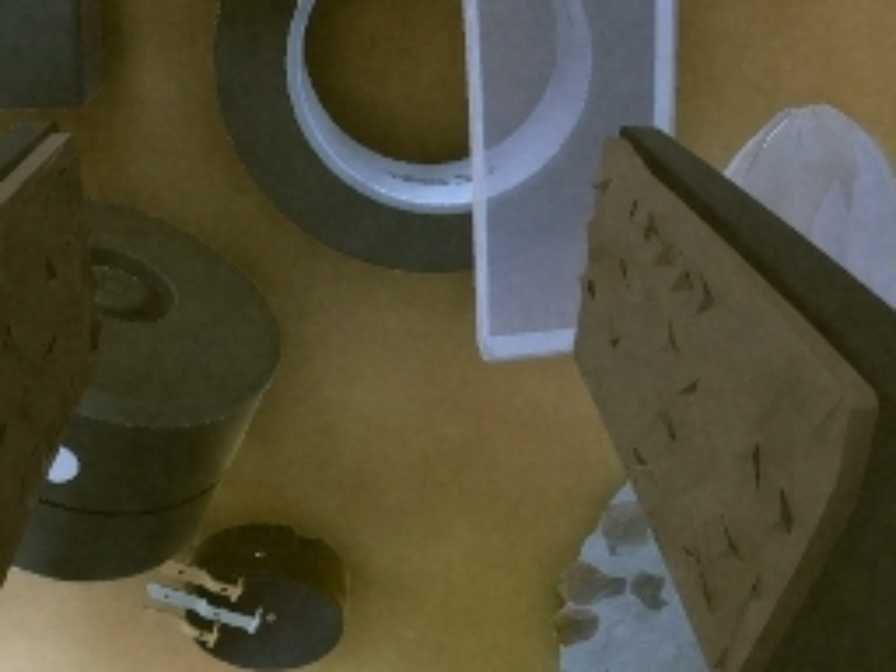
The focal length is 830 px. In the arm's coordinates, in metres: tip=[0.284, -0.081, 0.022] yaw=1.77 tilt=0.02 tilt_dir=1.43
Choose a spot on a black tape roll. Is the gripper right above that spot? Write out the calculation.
Black tape roll: pixel (271, 106)
Going straight down, the gripper lands at: (331, 88)
Error right in the picture ~ -0.009 m
Error up in the picture ~ 0.002 m
Picture right, in the arm's axes = (cos(yaw), sin(yaw)) = (cos(1.77), sin(1.77)) = (-0.198, 0.980)
Picture up, in the arm's axes = (-sin(yaw), cos(yaw)) = (-0.980, -0.198)
Move = error right * picture right + error up * picture up = -0.009 * (-0.198, 0.980) + 0.002 * (-0.980, -0.198) = (0.000, -0.009) m
Target = tip + move = (0.284, -0.081) + (0.000, -0.009) = (0.284, -0.090) m
Distance to move = sqrt(0.000**2 + (-0.009)**2) = 0.009 m
Lined up (within 0.02 m)? 0.009 < 0.02, so yes
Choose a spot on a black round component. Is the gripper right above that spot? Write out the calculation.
Black round component: pixel (278, 624)
Going straight down, the gripper lands at: (331, 88)
Error right in the picture ~ -0.011 m
Error up in the picture ~ -0.116 m
Picture right, in the arm's axes = (cos(yaw), sin(yaw)) = (cos(1.77), sin(1.77)) = (-0.198, 0.980)
Picture up, in the arm's axes = (-sin(yaw), cos(yaw)) = (-0.980, -0.198)
Move = error right * picture right + error up * picture up = -0.011 * (-0.198, 0.980) + (-0.116) * (-0.980, -0.198) = (0.116, 0.012) m
Target = tip + move = (0.284, -0.081) + (0.116, 0.012) = (0.400, -0.069) m
Distance to move = sqrt(0.116**2 + 0.012**2) = 0.117 m
Lined up (within 0.02 m)? 0.117 >= 0.02, so no
